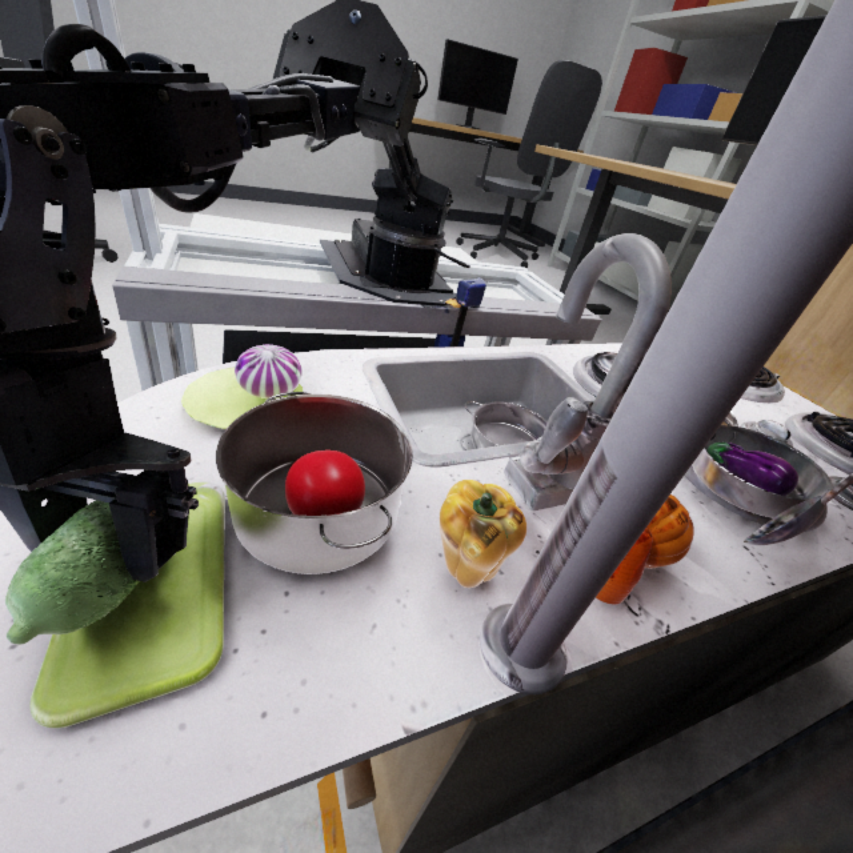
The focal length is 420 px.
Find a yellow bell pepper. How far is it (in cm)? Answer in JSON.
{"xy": [472, 527], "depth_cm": 22.3}
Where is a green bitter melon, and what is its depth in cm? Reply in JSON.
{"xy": [59, 585], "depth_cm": 17.1}
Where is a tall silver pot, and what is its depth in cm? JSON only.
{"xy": [305, 540], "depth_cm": 22.5}
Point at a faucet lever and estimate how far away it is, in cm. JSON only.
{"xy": [565, 429], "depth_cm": 27.1}
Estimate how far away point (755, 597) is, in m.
0.289
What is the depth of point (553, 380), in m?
0.517
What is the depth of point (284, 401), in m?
0.289
